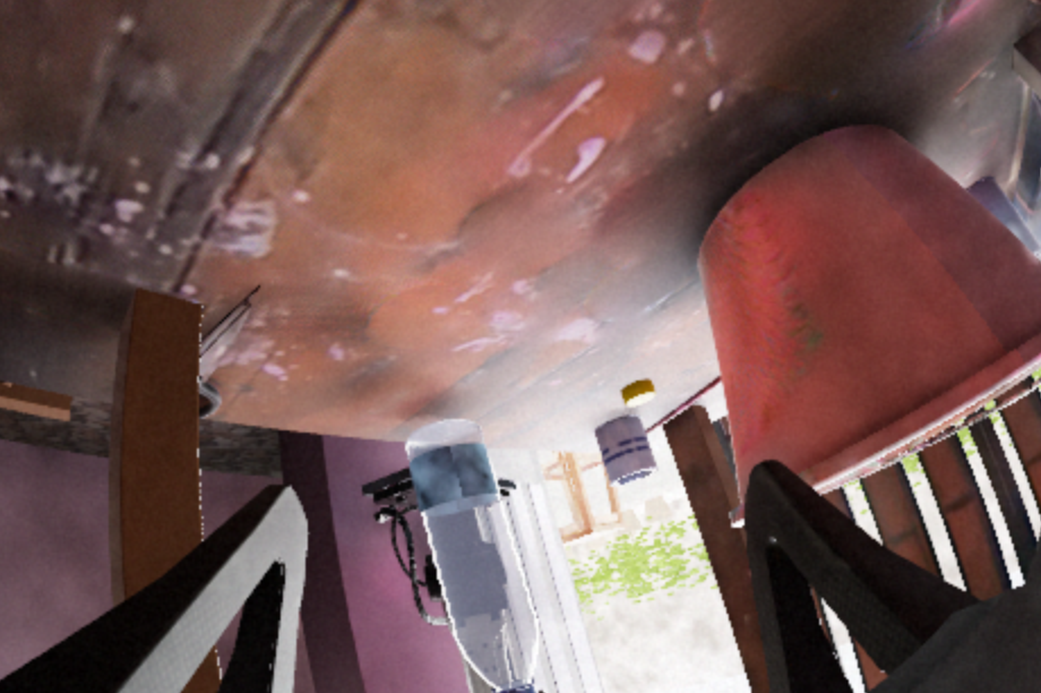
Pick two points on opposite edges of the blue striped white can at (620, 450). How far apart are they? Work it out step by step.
Real size ≈ 5.2 cm
Opposite edges: (602, 457), (649, 441)
Apparent size = √((649 − 602)² + (457 − 441)²) = 50 px
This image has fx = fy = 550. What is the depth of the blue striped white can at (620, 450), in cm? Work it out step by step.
Distance = focal length × real size / apparent size = 550 × 5.2 / 50 = 57.2 cm
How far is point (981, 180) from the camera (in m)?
0.33
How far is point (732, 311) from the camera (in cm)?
26.8
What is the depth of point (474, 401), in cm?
43.5
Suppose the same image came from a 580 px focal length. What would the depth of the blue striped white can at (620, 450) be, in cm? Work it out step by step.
Distance = focal length × real size / apparent size = 580 × 5.2 / 50 = 60.3 cm
